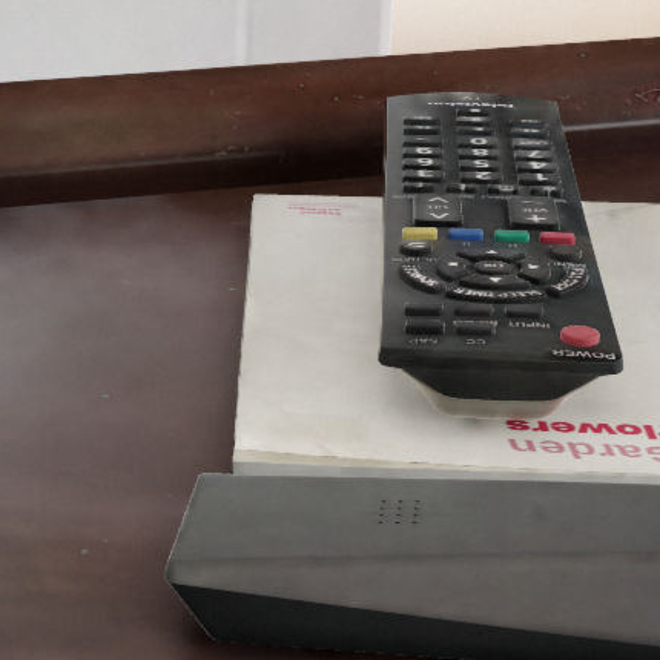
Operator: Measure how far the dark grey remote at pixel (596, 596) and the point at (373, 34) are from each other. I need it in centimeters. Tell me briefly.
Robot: About 151.1 centimetres apart.
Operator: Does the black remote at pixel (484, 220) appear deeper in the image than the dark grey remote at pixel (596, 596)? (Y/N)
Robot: Y
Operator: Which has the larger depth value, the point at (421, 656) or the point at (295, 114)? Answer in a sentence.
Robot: The point at (295, 114) lies farther out.
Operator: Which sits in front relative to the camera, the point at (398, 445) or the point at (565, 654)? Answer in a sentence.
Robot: The point at (565, 654) sits closer.
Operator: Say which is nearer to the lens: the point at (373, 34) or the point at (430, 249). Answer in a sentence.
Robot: The point at (430, 249) is closer to the camera.
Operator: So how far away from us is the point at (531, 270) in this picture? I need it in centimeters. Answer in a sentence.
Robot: The point at (531, 270) sits about 51.0 centimetres away.
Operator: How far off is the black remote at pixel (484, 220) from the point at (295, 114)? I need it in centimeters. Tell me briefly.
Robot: Straight line: 14.7 centimetres.
